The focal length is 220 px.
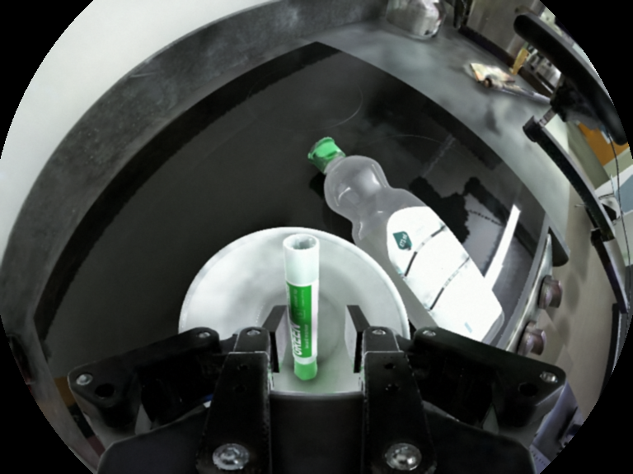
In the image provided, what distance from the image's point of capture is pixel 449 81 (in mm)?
306

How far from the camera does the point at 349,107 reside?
25.8 cm

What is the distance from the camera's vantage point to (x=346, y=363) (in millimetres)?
155

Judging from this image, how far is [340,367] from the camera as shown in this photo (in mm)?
155

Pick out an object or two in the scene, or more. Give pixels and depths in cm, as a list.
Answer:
- flat rectangular slab (495,72): 32.2 cm

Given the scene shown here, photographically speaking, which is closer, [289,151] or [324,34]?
[289,151]

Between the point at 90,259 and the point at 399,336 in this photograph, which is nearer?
the point at 399,336

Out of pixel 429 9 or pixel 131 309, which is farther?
pixel 429 9

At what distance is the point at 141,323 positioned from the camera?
0.176 m

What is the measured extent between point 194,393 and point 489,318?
0.194m

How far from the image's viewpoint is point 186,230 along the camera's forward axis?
207mm

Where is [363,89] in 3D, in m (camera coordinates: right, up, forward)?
(0.067, 0.214, 0.271)

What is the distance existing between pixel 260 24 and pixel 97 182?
0.383 meters

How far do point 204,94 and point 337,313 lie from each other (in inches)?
14.51

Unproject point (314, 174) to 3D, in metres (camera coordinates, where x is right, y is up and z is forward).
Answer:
(-0.002, 0.065, 0.226)

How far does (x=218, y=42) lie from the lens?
0.238 metres

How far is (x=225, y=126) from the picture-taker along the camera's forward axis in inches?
9.74

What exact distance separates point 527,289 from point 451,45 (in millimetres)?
630
